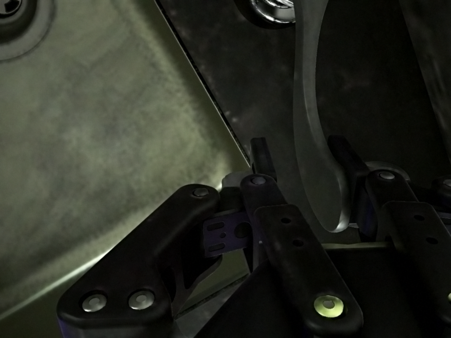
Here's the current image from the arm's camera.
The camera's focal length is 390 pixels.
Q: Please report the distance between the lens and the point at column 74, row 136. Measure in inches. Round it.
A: 14
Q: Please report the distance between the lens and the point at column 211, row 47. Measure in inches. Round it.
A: 9
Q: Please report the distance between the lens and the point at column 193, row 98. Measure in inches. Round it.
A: 14
